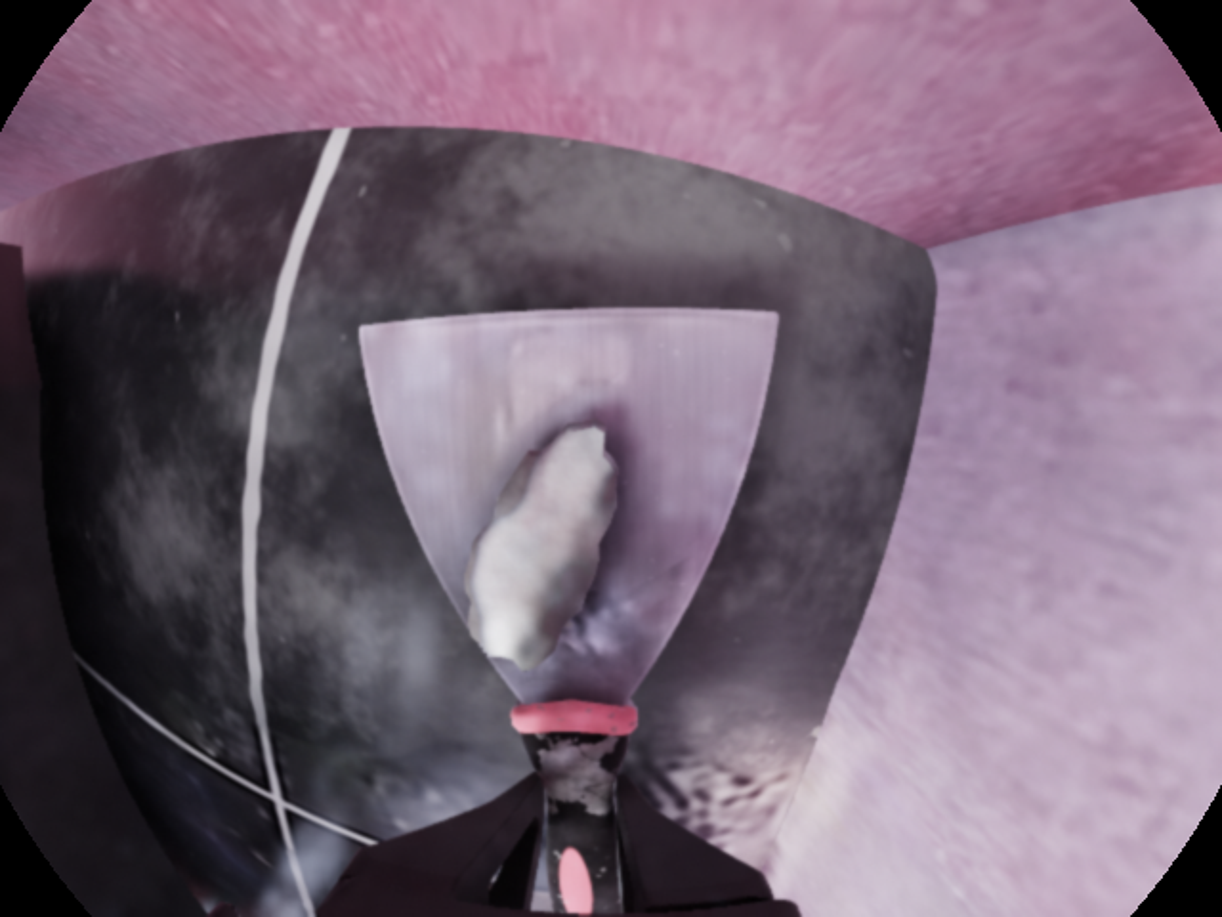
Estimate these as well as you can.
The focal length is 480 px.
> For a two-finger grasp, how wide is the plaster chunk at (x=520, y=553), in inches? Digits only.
0.9
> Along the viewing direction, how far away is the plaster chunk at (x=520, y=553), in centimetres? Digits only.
9.2
